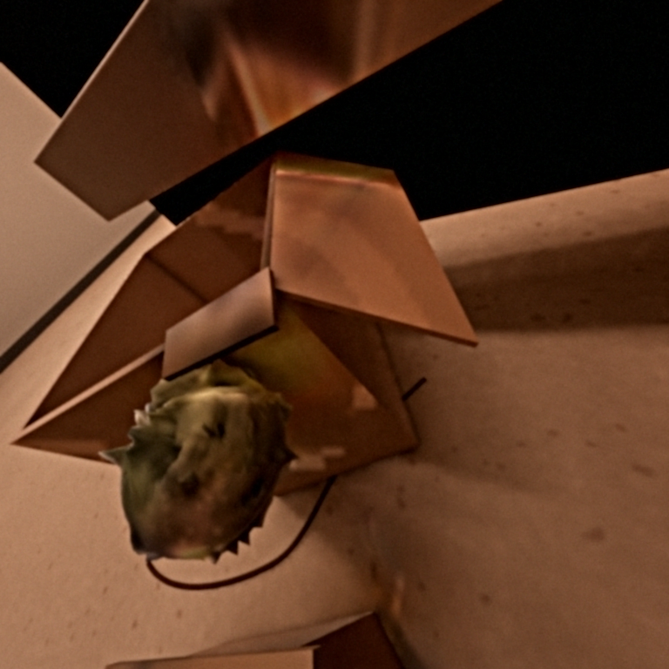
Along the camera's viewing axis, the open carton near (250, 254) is 16 inches out.
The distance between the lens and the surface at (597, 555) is 9 inches.
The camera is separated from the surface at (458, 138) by 11 inches.
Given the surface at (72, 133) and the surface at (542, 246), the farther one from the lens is the surface at (542, 246).
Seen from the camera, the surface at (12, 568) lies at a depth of 23 inches.
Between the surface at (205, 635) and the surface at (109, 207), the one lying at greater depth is the surface at (109, 207).
